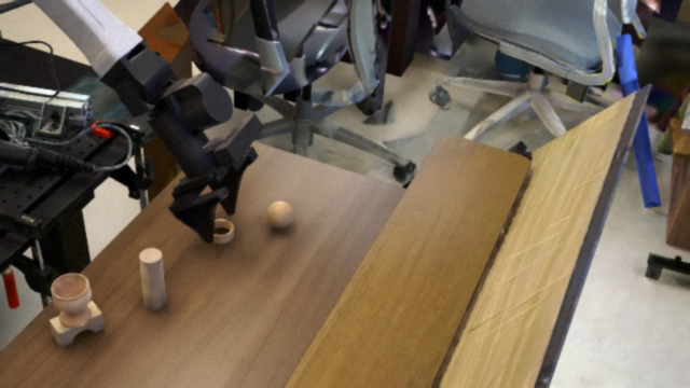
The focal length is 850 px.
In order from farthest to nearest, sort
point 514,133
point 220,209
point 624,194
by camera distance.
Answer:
point 514,133, point 624,194, point 220,209

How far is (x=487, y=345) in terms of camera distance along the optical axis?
944mm

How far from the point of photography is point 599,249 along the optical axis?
239.2cm

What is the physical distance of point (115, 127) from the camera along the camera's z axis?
138.7 centimetres

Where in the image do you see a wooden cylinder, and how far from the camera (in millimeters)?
(154, 281), 1142 millimeters

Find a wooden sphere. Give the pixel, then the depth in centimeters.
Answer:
(281,215), 129.9 centimeters

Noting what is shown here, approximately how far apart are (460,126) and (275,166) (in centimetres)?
147.2

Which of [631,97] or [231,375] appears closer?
[231,375]

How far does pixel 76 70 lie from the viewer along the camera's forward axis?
1598 mm

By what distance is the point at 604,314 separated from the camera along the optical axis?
2.198 meters

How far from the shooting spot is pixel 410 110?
9.438ft

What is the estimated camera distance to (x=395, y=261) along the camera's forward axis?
1094mm

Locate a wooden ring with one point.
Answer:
(230, 234)

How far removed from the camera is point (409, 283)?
1064mm

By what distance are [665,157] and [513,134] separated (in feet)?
1.614

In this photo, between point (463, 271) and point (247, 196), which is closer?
point (463, 271)

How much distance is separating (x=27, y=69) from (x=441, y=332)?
99.8 centimetres

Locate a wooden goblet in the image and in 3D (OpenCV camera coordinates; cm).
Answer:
[73,314], at (-35.1, 15.6, 110.2)

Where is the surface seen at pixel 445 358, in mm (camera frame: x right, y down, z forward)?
(116, 189, 981)

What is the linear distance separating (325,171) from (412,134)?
135.5cm

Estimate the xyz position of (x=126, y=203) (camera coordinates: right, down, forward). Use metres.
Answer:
(-0.618, 0.026, 2.412)

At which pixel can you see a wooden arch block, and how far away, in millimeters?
(96, 320), 1127 millimeters
